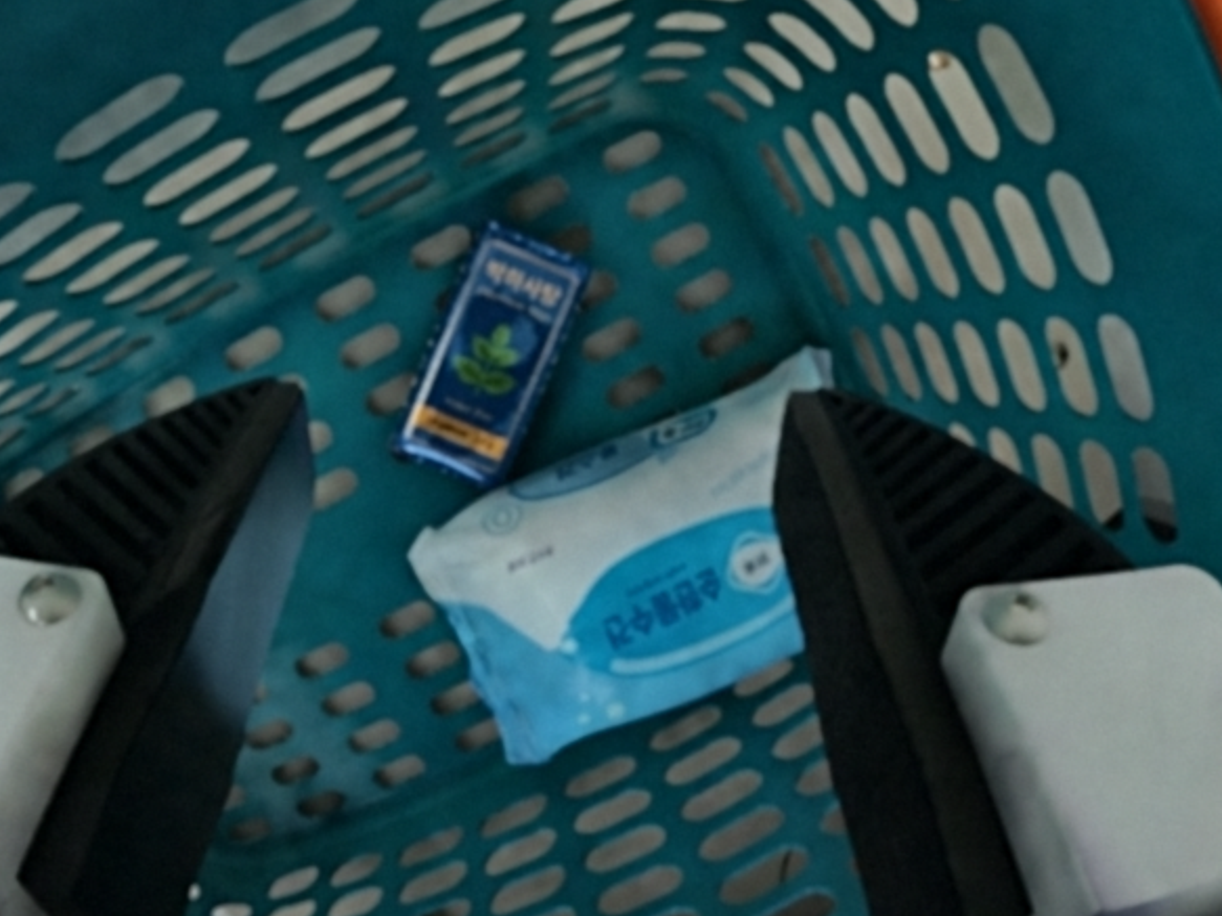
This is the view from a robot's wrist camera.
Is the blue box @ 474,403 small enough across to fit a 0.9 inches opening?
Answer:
Nope.
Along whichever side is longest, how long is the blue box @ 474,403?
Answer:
The estimated length of the blue box @ 474,403 is 3.1 inches.
